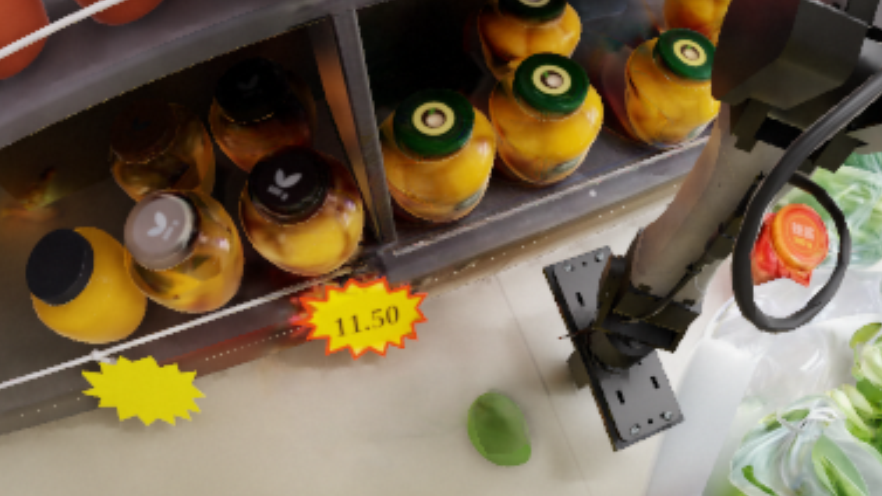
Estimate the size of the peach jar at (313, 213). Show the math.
Actual size ≈ 12.9 cm
Edges: (243, 191), (362, 230)
Size in pixels = √((362 - 243)² + (230 - 191)²) = 125 px
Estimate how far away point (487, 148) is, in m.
0.587
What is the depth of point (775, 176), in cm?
13.7
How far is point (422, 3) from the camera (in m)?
0.674
